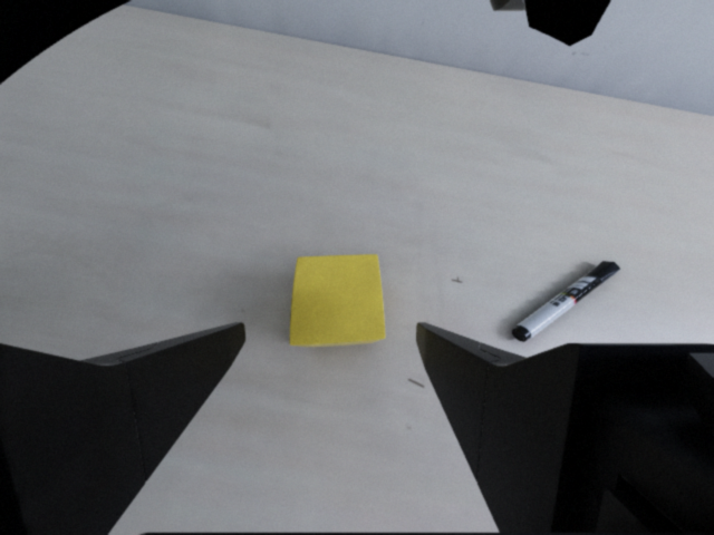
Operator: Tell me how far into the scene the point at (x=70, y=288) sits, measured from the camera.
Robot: around 18.9cm
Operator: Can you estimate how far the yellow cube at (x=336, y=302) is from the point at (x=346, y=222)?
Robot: around 11.7cm
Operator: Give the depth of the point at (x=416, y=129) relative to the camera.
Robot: around 29.8cm
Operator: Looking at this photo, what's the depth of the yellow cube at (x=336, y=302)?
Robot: around 14.3cm
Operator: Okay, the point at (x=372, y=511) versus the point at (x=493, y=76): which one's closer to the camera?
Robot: the point at (x=372, y=511)
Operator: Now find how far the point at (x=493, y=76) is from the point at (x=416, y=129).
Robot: around 20.6cm
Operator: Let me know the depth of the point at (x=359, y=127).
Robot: around 29.0cm
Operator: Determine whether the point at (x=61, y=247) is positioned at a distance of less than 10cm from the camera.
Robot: no
